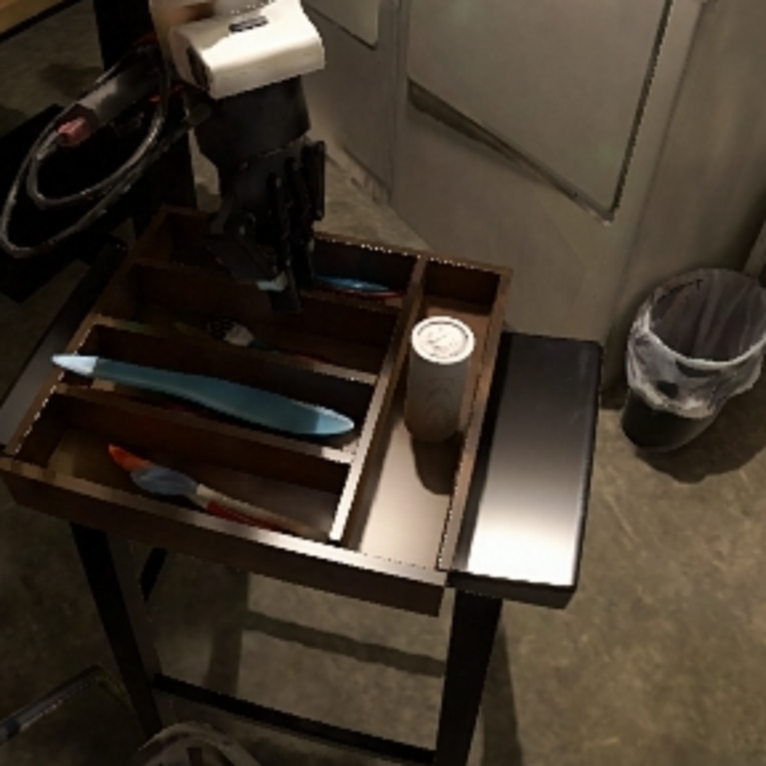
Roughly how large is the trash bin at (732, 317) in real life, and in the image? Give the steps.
Real span ≈ 35.6 cm
Edge pixels: (663, 451), (724, 269)
Apparent span = √((724 - 663)² + (451 - 269)²) = 192 px
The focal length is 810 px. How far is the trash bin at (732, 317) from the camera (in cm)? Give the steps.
Distance = focal length · real span / apparent span = 810 · 35.6 / 192 = 150.2 cm
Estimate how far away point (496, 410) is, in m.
0.616
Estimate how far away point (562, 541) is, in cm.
53.4
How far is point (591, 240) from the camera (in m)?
1.306
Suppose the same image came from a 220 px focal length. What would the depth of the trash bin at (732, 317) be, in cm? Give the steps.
Distance = focal length · real span / apparent span = 220 · 35.6 / 192 = 40.8 cm
